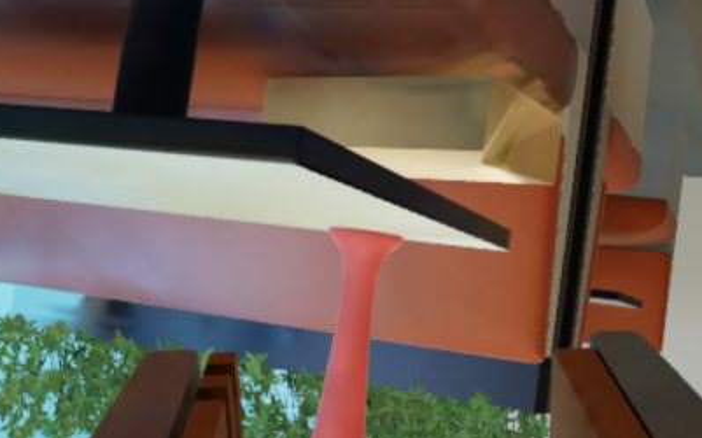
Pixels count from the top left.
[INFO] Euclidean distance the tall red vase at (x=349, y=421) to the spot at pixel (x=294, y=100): 2 feet.
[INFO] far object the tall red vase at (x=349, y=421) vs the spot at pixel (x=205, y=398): The tall red vase at (x=349, y=421).
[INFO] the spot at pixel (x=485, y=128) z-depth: 4 feet.
